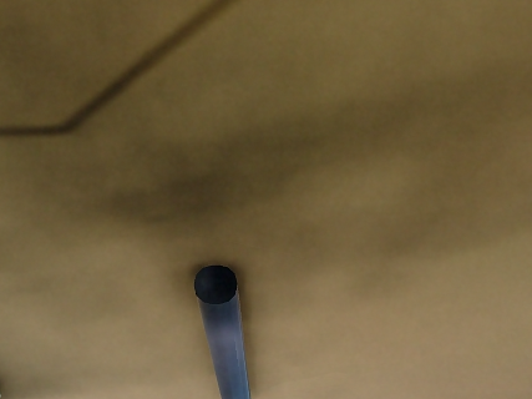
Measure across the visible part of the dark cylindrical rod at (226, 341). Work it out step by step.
Real size: about 1.1 cm
Edges: (208, 344), (243, 339)
Apparent size = sqrt((243 - 208)^2 + (344 - 339)^2) = 35 px
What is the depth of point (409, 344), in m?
0.205
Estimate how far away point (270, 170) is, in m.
0.126
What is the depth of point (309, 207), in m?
0.138
